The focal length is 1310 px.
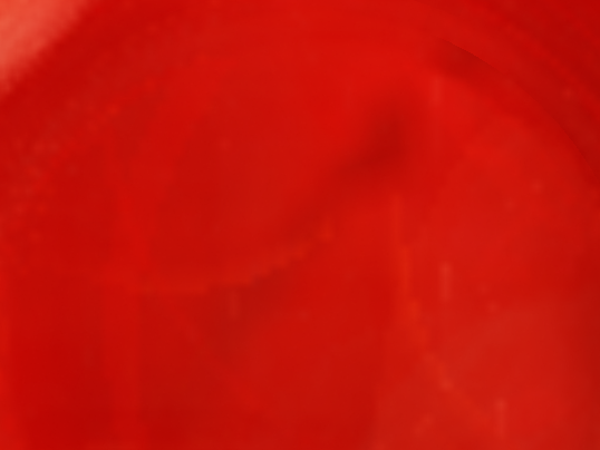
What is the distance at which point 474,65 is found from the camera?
10.5 centimetres

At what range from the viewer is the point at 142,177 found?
0.338 feet

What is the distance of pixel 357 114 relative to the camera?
104 millimetres

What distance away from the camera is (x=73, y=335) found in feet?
0.331

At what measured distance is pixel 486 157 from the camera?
0.104 metres

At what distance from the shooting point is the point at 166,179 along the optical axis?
0.103 metres

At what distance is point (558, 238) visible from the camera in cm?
10.3

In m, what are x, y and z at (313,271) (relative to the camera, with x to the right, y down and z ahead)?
(0.001, 0.004, 0.102)

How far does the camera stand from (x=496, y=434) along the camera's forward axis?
100 millimetres

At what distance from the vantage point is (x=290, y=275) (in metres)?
0.102

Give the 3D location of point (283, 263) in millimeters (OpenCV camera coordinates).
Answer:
(-1, 3, 102)

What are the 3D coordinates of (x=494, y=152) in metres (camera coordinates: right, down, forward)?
(0.015, -0.006, 0.104)
